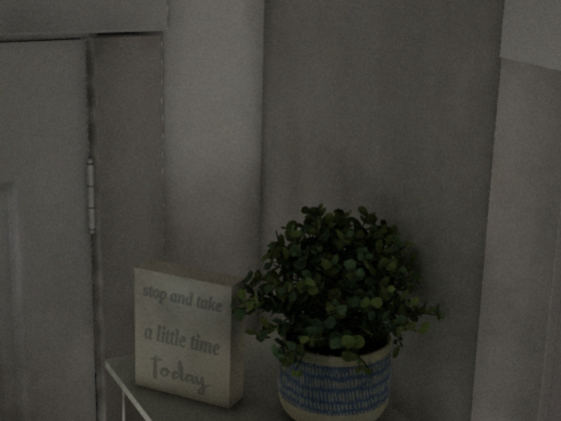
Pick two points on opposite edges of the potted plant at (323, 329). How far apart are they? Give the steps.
Actual span ~ 26.0 cm
Endpoints: (279, 397), (390, 226)
Span in the image = sqrt((390 - 279)**2 + (397 - 226)**2) = 204 px
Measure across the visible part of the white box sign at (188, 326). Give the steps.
Actual span ~ 17.8 cm
Endpoints: (187, 398), (190, 266)
Span in the image = sqrt((190 - 187)**2 + (398 - 266)**2) = 132 px
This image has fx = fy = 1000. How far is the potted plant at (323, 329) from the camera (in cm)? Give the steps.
Depth = focal length * actual span / span in the image = 1000 * 26.0 / 204 = 127.5 cm
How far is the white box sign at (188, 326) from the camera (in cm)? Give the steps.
Depth = focal length * actual span / span in the image = 1000 * 17.8 / 132 = 134.8 cm
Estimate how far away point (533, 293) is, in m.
1.106
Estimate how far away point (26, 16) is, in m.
1.419
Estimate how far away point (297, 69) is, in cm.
154.6
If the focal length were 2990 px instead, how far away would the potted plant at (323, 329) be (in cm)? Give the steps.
Depth = focal length * actual span / span in the image = 2990 * 26.0 / 204 = 381.1 cm
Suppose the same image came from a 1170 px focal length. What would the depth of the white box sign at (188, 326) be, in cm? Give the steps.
Depth = focal length * actual span / span in the image = 1170 * 17.8 / 132 = 157.8 cm
